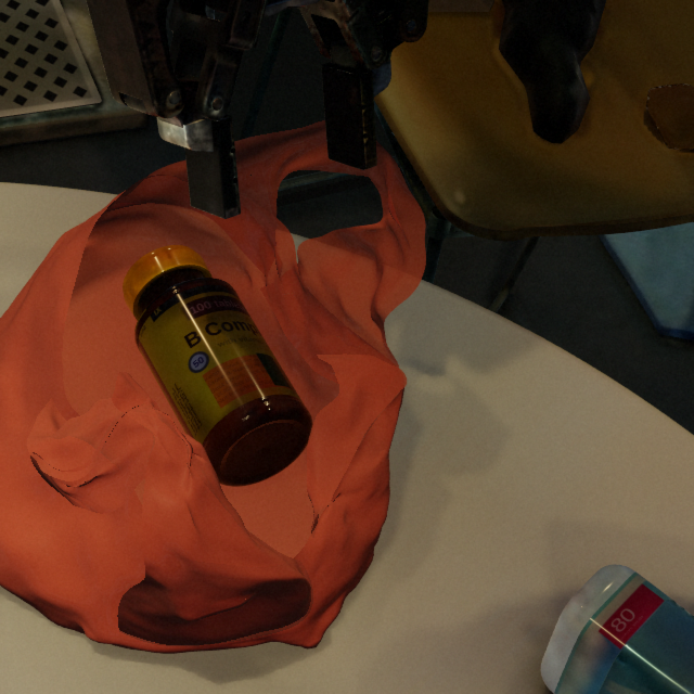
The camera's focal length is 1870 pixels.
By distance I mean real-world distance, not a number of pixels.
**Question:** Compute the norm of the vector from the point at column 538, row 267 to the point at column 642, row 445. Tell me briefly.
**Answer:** About 5.4ft.

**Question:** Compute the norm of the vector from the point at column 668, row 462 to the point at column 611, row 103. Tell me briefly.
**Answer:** About 2.6ft.

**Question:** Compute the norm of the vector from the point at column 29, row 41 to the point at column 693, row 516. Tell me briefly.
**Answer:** About 6.1ft.

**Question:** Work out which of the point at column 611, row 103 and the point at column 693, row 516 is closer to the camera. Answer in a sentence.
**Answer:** The nearer one is the point at column 693, row 516.

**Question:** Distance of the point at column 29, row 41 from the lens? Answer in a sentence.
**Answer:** It's roughly 8.3ft from the lens.

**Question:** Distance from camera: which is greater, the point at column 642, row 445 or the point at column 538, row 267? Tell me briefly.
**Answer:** Looks like the point at column 538, row 267.

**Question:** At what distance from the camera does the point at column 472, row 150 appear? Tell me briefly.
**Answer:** Approximately 4.9ft.

